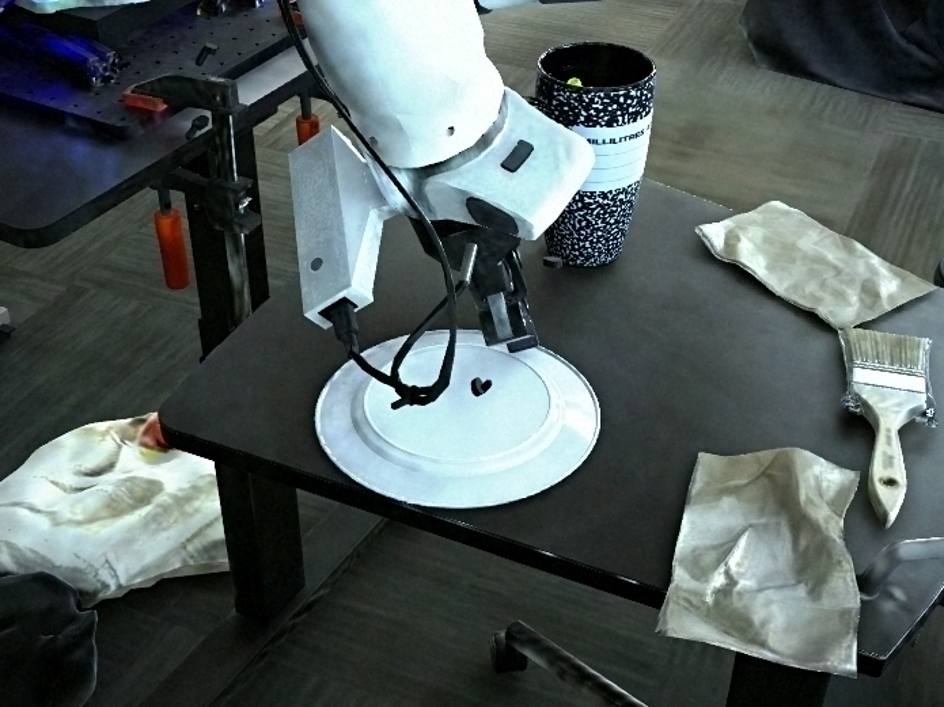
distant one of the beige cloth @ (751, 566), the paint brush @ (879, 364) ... the paint brush
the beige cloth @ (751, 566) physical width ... 10.0 cm
